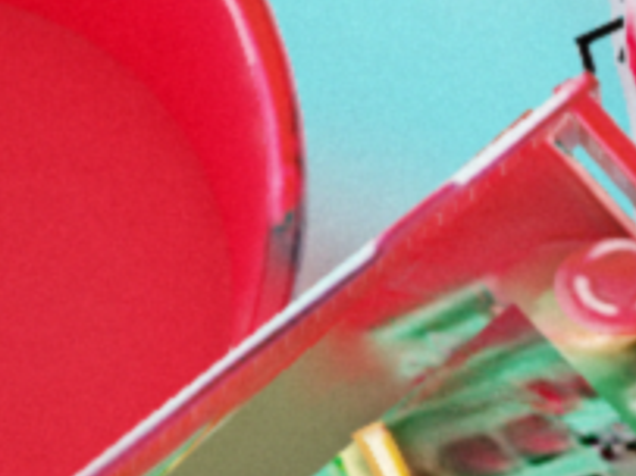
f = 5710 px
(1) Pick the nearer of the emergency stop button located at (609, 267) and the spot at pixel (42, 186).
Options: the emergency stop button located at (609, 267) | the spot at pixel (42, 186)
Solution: the emergency stop button located at (609, 267)
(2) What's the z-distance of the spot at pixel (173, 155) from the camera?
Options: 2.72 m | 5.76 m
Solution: 2.72 m
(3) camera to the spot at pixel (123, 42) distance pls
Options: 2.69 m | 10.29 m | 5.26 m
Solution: 2.69 m
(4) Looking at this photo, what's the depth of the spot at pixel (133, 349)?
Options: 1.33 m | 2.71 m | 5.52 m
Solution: 2.71 m
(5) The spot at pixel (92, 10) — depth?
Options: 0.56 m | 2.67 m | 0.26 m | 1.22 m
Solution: 2.67 m
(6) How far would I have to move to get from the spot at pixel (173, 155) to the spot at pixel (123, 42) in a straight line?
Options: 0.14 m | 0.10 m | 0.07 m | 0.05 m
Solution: 0.07 m
